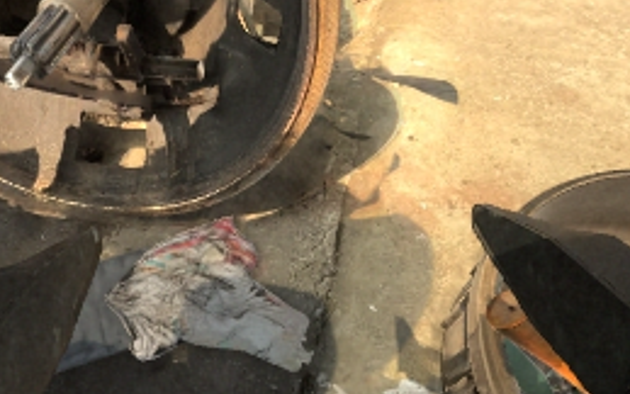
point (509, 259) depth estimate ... 11.7cm.
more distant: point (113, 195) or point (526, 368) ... Point (113, 195).
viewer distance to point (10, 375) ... 7.4cm.
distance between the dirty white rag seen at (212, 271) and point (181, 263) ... 3.8cm.
